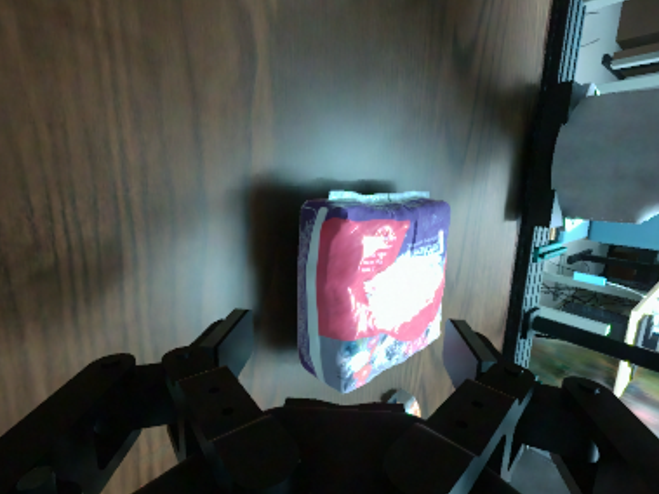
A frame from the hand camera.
[INFO] point [468, 65] distance to camera: 31.9 cm.
[INFO] front-most of point [482, 282], point [522, 402]: Point [522, 402].
[INFO] camera range to point [611, 446]: 6.9 cm.
